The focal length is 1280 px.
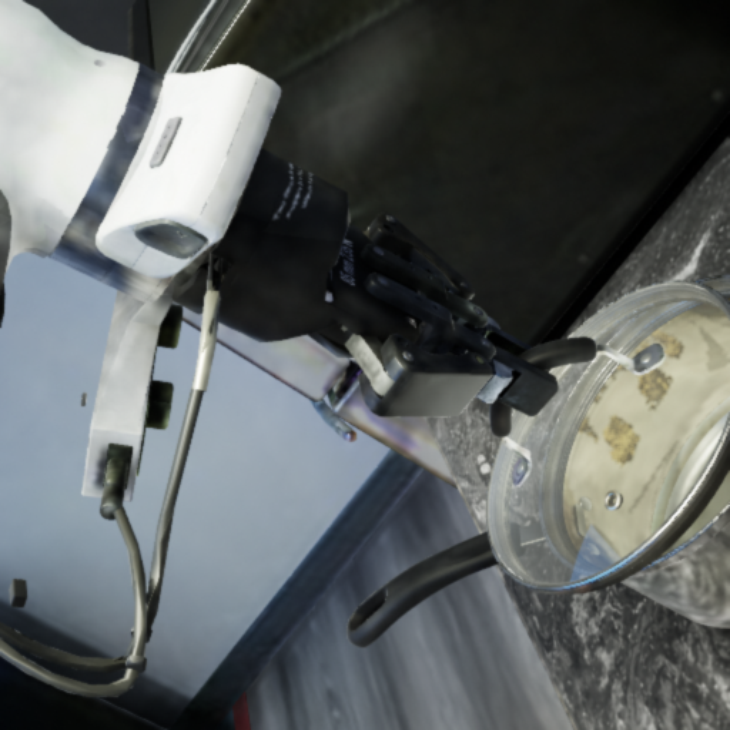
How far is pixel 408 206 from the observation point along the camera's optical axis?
36.18 inches

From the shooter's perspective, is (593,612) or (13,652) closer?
(13,652)

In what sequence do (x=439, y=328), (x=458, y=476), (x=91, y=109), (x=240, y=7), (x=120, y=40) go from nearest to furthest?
1. (x=91, y=109)
2. (x=439, y=328)
3. (x=240, y=7)
4. (x=458, y=476)
5. (x=120, y=40)

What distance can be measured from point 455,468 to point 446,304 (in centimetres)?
46.0

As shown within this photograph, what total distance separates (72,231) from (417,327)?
15.1 cm

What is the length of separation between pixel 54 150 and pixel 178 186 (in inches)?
2.32

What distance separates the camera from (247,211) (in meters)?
0.508

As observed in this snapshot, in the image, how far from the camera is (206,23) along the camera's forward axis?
3.042ft

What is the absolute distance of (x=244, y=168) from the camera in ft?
1.497

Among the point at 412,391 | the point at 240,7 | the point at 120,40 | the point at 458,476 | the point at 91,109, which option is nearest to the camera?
the point at 91,109

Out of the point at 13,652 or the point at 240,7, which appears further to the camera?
the point at 240,7

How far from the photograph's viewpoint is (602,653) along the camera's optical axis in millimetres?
763

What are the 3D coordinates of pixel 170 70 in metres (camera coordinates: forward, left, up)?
(0.882, 0.134, 0.202)

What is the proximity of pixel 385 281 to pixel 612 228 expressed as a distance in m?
0.448

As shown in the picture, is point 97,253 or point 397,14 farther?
point 397,14

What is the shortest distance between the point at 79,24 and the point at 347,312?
3.649 feet

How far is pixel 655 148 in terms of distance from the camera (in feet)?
3.057

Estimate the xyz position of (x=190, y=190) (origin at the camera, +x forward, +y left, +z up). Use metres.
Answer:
(0.449, 0.061, 0.061)

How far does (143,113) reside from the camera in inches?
19.27

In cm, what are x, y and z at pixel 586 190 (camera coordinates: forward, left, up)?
(93.7, -16.2, 12.7)

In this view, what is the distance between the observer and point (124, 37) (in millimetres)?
1531

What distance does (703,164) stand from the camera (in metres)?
0.948

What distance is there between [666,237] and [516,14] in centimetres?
19.9
